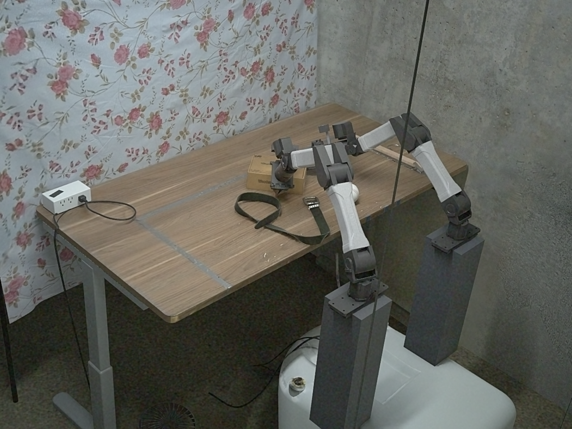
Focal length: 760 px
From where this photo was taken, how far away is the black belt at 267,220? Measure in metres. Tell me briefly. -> Looks like 2.46 m.
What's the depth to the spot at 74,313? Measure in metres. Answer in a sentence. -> I'd say 3.35 m.
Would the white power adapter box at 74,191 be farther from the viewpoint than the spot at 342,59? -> no
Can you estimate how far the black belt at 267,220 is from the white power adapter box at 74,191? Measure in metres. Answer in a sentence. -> They're about 0.64 m apart.
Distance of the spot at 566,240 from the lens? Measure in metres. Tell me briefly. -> Roughly 2.80 m.
